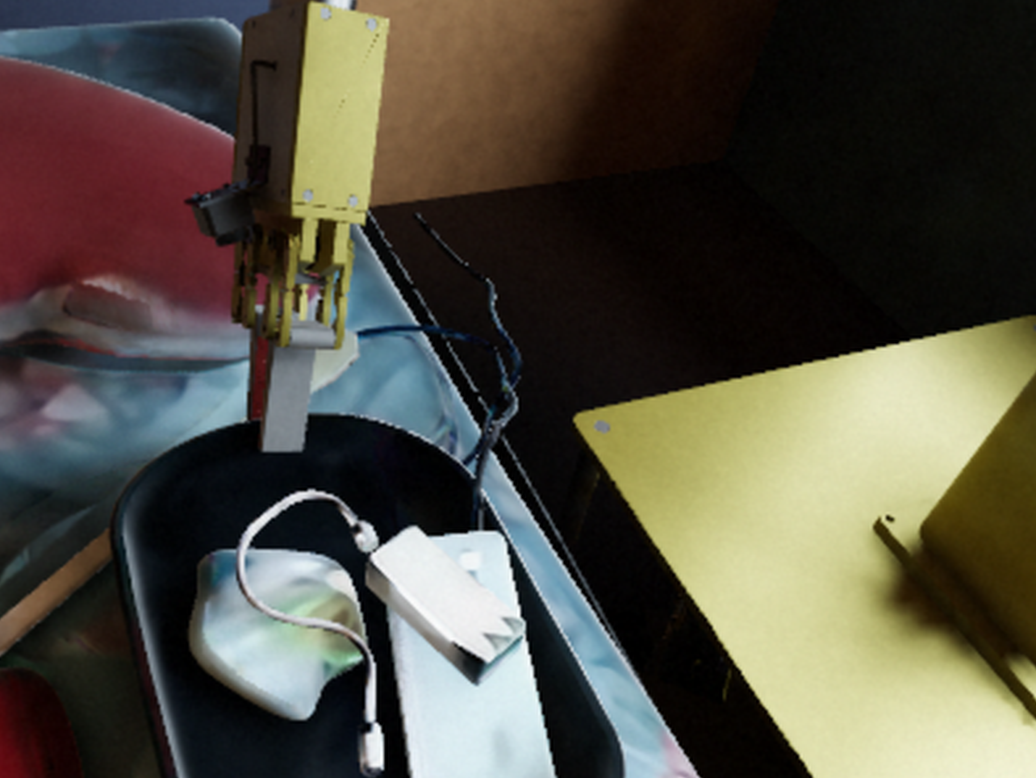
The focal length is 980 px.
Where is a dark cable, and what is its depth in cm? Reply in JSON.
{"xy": [485, 456], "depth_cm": 52.2}
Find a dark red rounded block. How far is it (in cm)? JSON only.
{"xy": [1, 739], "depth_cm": 42.3}
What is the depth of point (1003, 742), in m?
0.596
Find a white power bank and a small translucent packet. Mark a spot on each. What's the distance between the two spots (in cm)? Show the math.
White power bank: pixel (477, 758), depth ≈ 42.7 cm
Small translucent packet: pixel (290, 679), depth ≈ 43.2 cm
Offset in the image plane ≈ 8.9 cm
Depth offset = 43.2 − 42.7 = 0.5 cm
Distance = √(offset in the image plane² + depth offset²) = √(8.9² + 0.5²) = 8.9 cm
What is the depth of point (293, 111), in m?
0.448
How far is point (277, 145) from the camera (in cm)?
46.7
